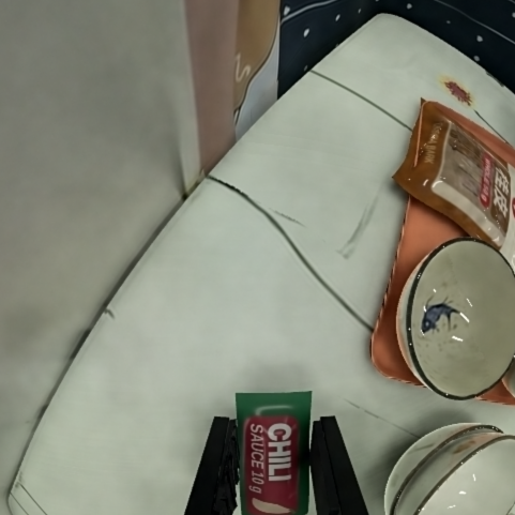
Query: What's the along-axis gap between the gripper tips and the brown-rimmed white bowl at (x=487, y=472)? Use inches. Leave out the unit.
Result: 0.4
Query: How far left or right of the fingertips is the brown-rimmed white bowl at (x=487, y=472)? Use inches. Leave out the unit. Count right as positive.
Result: +7.1
